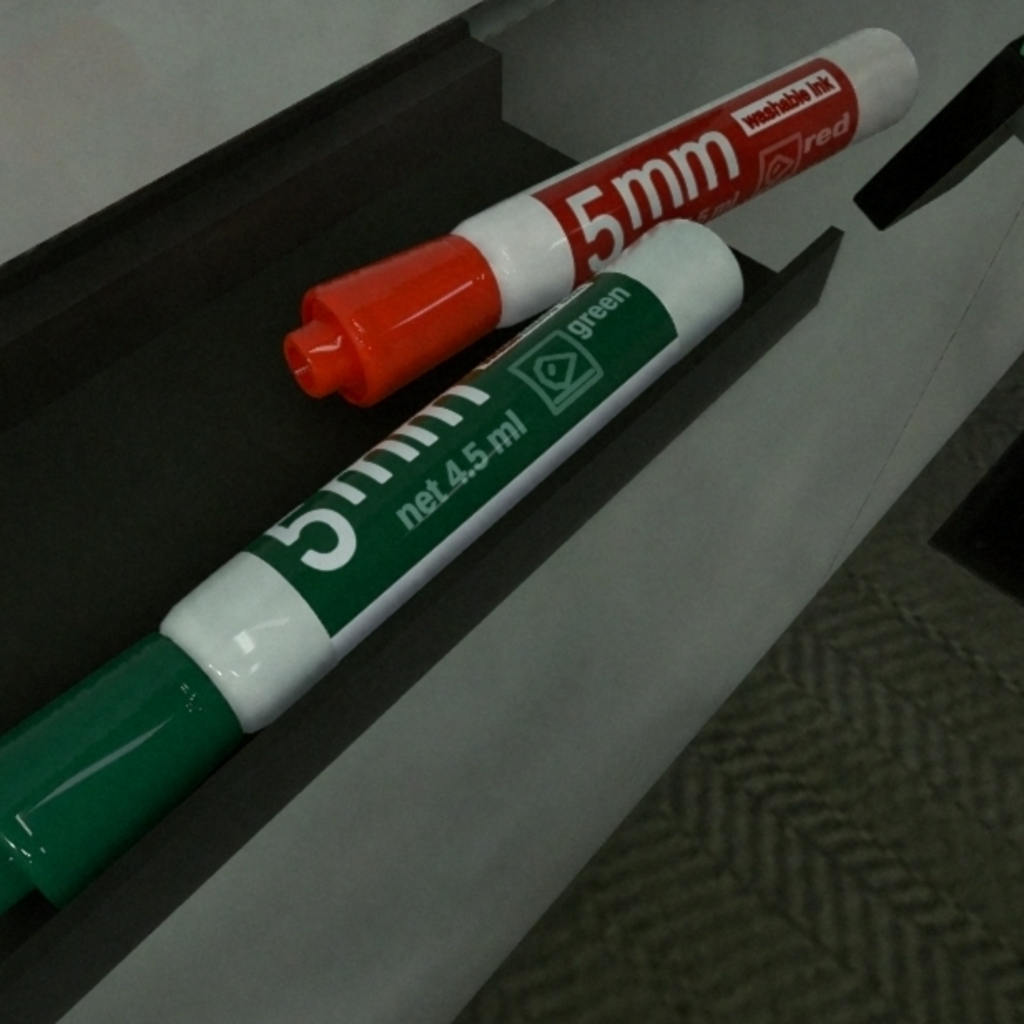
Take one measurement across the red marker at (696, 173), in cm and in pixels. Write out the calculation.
Actual span ≈ 1.7 cm
Opposite edges: (670, 121), (718, 216)
Span in the image = √((718 - 670)² + (216 - 121)²) = 106 px
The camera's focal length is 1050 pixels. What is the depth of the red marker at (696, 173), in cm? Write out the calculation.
Depth = focal length × actual span / span in the image = 1050 × 1.7 / 106 = 16.8 cm
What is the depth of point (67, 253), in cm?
15.1
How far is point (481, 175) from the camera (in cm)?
18.8
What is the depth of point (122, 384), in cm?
15.6
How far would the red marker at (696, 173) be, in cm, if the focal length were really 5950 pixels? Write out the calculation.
Depth = focal length × actual span / span in the image = 5950 × 1.7 / 106 = 95.4 cm
